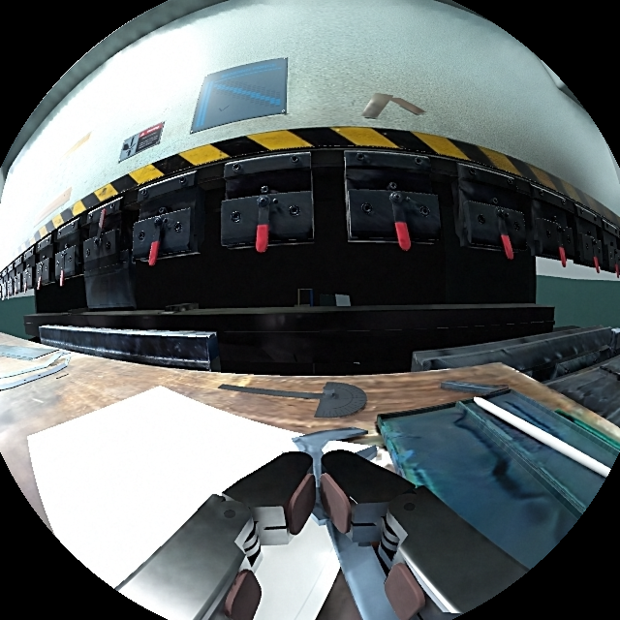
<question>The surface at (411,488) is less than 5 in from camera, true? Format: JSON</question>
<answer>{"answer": true}</answer>
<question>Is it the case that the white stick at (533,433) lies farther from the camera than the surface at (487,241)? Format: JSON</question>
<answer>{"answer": false}</answer>
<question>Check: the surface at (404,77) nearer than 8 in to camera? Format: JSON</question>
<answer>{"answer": false}</answer>
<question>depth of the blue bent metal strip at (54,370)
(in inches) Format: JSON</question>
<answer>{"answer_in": 10.0}</answer>
